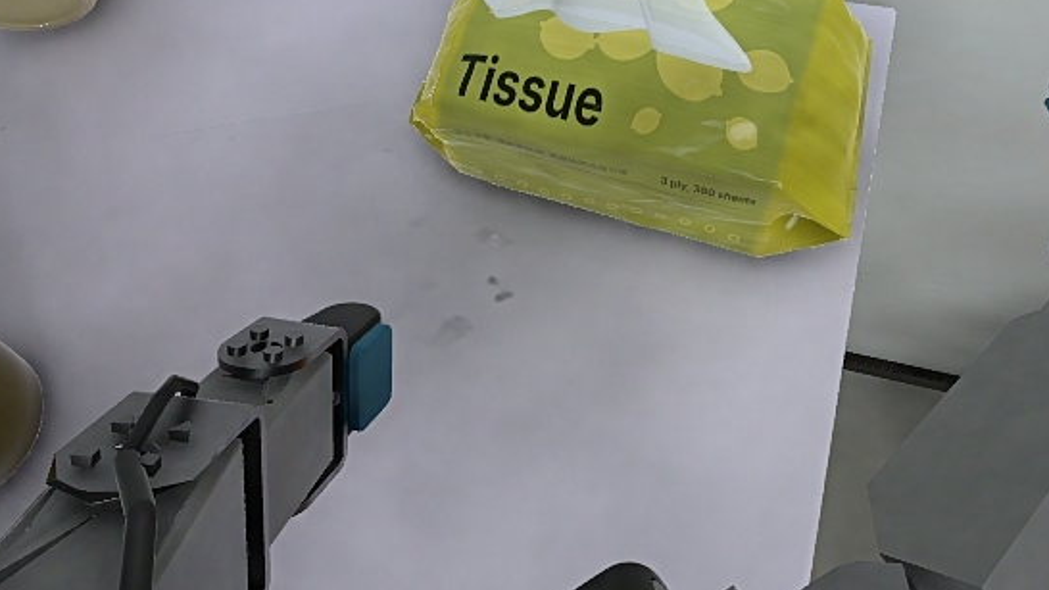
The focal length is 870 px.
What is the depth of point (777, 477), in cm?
35.4
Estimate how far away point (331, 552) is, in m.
0.367
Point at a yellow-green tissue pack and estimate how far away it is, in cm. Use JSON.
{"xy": [611, 158], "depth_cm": 35.5}
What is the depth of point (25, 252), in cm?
44.6
